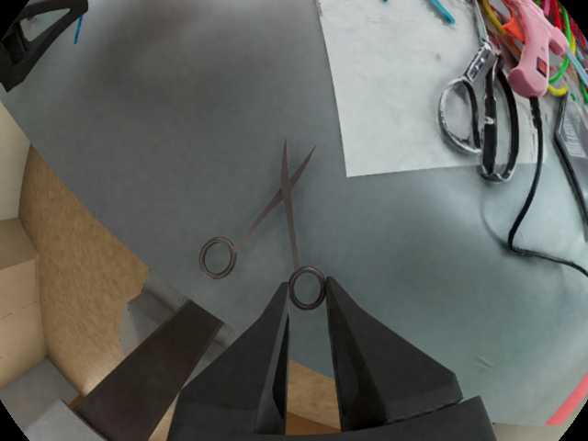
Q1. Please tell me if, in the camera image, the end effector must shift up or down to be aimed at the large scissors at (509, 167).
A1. up

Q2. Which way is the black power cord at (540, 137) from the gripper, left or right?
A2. right

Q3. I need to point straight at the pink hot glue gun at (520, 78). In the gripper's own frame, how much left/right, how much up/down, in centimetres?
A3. right: 14.1 cm / up: 12.4 cm

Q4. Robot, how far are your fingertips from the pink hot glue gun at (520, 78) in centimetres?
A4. roughly 19.1 cm

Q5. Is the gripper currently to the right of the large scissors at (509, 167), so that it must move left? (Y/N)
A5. N

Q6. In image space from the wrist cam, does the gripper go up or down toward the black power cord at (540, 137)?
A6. up

